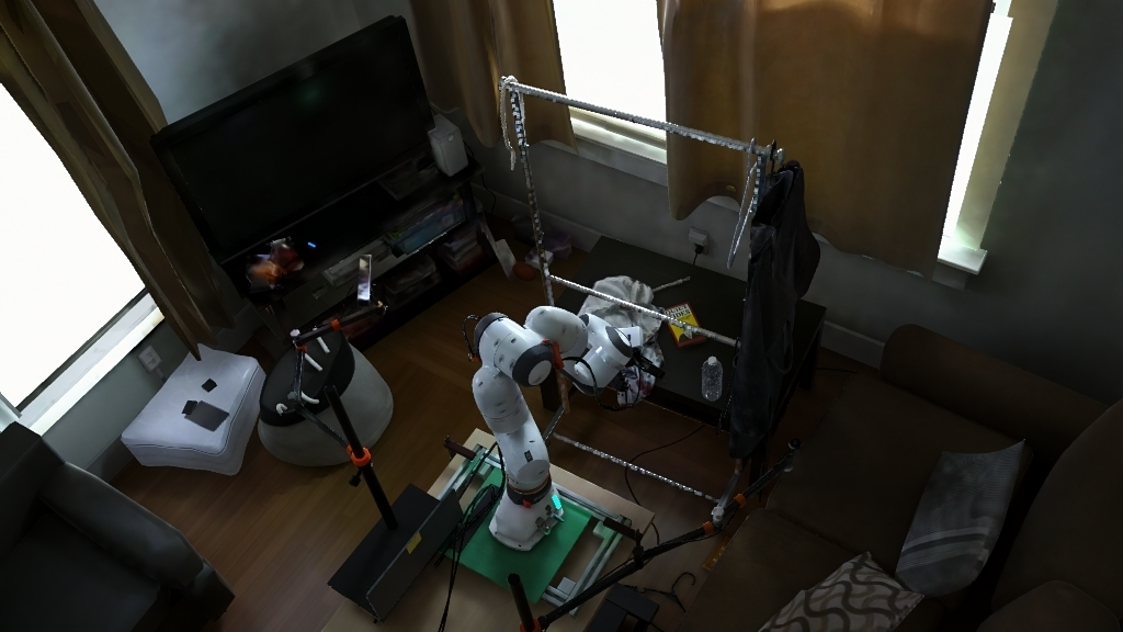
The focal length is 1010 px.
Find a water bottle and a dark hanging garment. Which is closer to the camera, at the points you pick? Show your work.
Water bottle: pixel (711, 380), depth ≈ 329.2 cm
Dark hanging garment: pixel (771, 316), depth ≈ 261.5 cm
Depths: 261.5 < 329.2
Closer to the camera: dark hanging garment
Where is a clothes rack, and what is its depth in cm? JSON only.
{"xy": [537, 228], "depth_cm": 309.2}
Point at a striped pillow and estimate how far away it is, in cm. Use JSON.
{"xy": [941, 550], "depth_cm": 280.2}
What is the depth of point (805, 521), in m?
3.092
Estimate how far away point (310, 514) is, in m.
3.804
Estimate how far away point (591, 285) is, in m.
3.702
